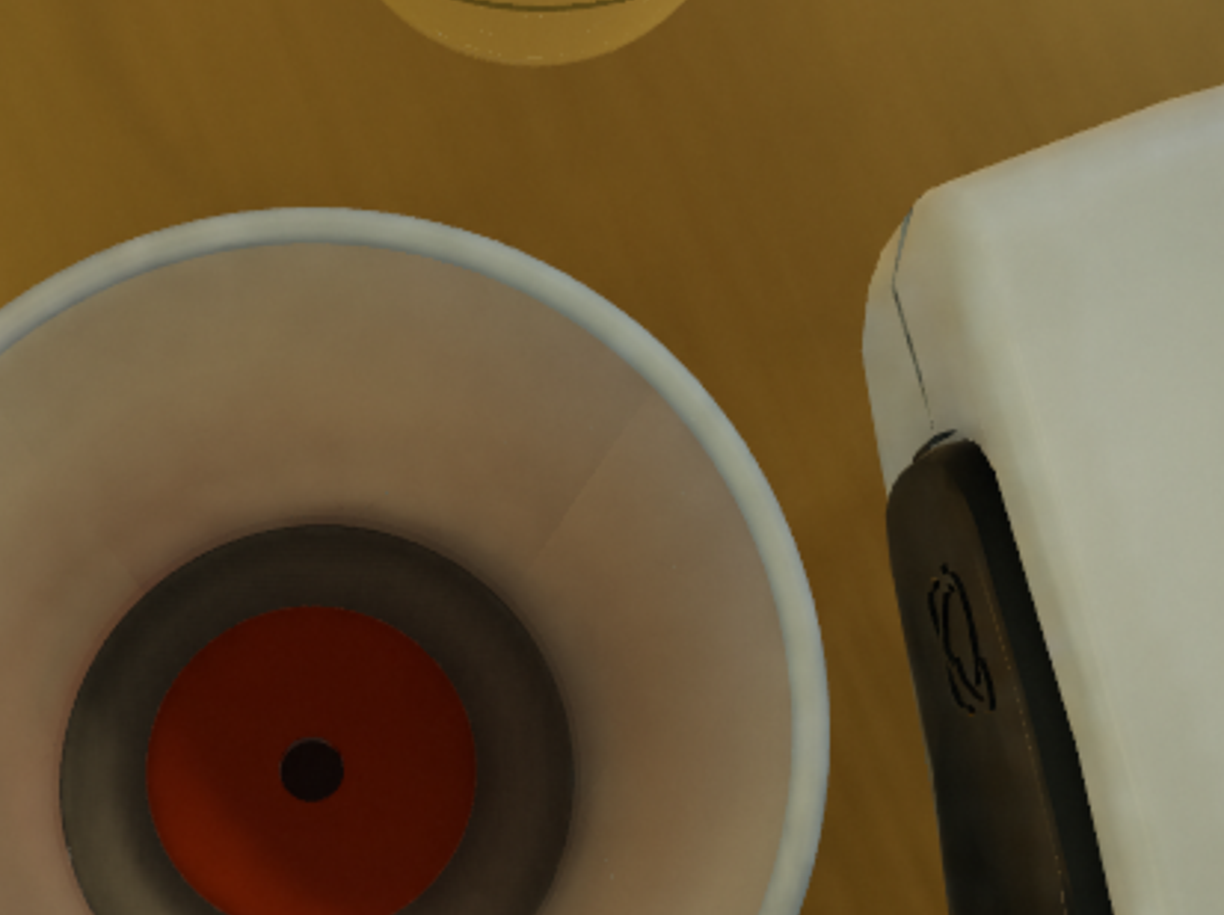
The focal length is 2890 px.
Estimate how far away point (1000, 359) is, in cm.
12.2
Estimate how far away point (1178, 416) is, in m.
0.120
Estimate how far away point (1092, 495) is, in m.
0.119
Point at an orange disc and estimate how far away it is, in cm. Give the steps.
Pixel: (401, 726)
Endpoints: (145, 772), (477, 772)
Size in pixels = 477 - 145 = 332 px
True size ≈ 3.8 cm
Depth = focal length * true size / size in pixels = 2890 * 3.8 / 332 = 33.1 cm
